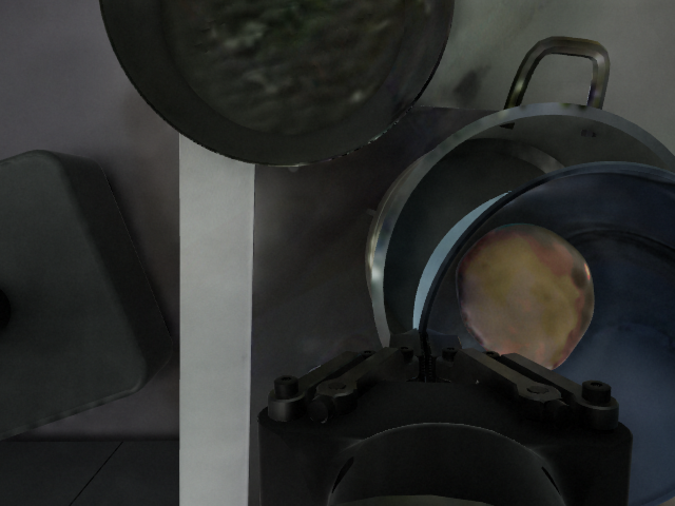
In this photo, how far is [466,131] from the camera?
1.049 feet

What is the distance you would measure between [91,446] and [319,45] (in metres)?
1.236

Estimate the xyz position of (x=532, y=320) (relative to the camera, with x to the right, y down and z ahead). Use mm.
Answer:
(112, 39, 271)

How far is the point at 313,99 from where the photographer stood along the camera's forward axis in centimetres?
49.1

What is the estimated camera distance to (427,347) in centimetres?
18.1

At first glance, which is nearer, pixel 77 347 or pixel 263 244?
pixel 263 244

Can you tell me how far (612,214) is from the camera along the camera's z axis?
0.872 feet

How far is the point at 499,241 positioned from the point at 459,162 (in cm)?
21.0

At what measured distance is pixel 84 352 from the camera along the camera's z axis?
1.103m

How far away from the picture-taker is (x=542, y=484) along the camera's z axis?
0.082m

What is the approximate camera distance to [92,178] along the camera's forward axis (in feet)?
3.842

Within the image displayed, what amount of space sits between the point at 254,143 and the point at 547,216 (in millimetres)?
303

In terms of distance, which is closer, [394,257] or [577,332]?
[577,332]

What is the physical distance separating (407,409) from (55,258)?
114.4cm

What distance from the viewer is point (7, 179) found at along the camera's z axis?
3.459 ft

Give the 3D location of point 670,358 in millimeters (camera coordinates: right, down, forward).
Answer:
(188, 60, 263)

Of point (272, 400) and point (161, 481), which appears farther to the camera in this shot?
point (161, 481)
